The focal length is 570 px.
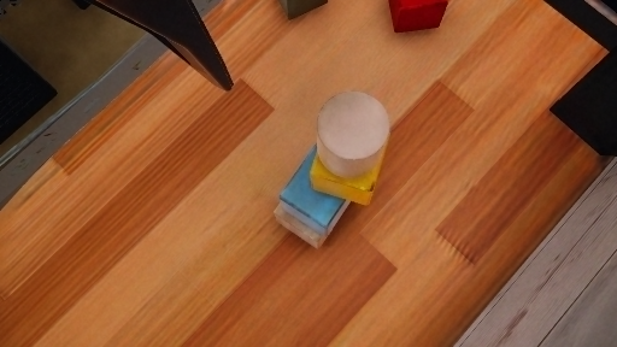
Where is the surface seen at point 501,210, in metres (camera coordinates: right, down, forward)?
(0.113, 0.022, 0.336)

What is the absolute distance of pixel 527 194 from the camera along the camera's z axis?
13.31 inches

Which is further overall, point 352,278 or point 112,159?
point 112,159

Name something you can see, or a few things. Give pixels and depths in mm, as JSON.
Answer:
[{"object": "wooden arch block", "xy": [294, 223], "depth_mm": 307}, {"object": "yellow block", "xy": [350, 192], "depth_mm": 262}, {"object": "blue block", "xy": [315, 212], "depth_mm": 279}, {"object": "cylinder", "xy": [354, 115], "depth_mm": 228}]

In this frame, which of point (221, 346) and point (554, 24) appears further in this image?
point (554, 24)

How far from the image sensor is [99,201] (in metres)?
0.344

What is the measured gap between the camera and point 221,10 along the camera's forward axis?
37.5 cm

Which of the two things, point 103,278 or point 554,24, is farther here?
point 554,24

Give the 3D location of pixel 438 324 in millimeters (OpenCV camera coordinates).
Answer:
(72, 84, 320)

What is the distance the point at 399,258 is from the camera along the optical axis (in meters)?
0.330

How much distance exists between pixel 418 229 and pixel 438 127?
0.065m

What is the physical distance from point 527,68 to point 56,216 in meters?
0.302

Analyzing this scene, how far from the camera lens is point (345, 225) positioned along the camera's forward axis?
33.6 cm

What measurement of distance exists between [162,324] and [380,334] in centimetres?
12.3

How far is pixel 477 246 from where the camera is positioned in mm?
331

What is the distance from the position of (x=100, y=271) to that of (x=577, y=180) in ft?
0.936

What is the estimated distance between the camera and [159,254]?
0.335 meters

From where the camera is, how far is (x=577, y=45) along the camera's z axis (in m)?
0.362
